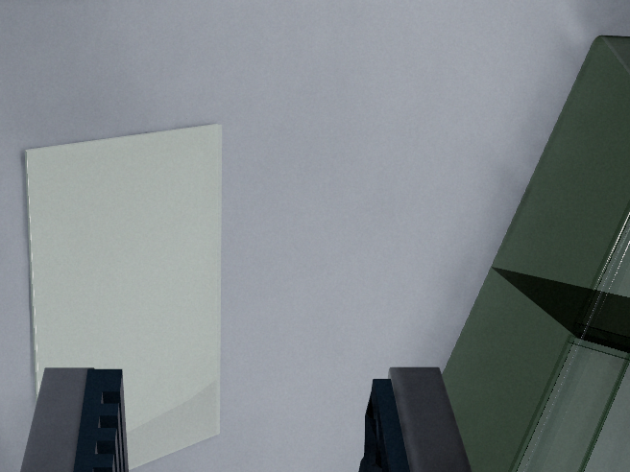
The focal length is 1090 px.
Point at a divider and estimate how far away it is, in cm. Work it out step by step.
Pixel: (109, 241)
Edge pixels: (122, 136), (137, 466)
Apparent span = sqrt((137 - 122)^2 + (466 - 136)^2) = 330 px
Real span ≈ 6.1 cm
Distance = focal length * real span / apparent span = 1090 * 6.1 / 330 = 20.1 cm
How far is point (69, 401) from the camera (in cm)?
12.1
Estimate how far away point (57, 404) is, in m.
0.121
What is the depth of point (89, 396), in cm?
12.2
